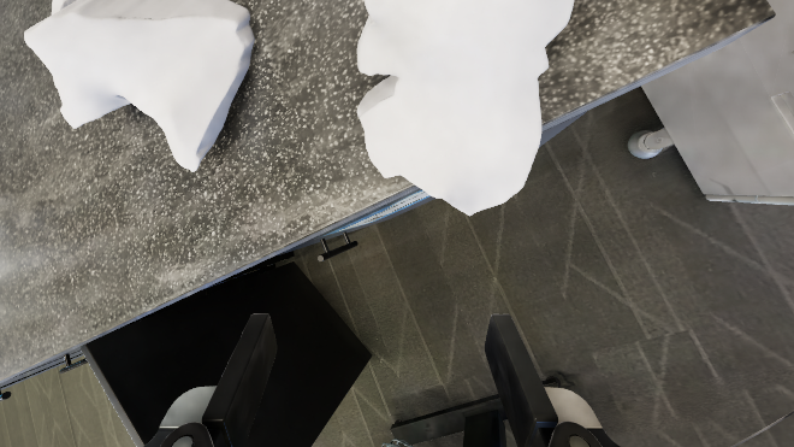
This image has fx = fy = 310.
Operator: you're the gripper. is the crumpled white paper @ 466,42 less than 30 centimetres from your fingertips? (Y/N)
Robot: Y
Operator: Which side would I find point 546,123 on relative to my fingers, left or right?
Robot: Right
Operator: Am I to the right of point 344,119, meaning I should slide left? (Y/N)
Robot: Y
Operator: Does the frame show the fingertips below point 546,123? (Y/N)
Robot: Y
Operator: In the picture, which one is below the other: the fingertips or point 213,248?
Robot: The fingertips
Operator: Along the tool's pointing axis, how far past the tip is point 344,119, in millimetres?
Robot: 107 millimetres
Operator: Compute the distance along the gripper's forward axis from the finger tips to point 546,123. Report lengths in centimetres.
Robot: 6.8 centimetres
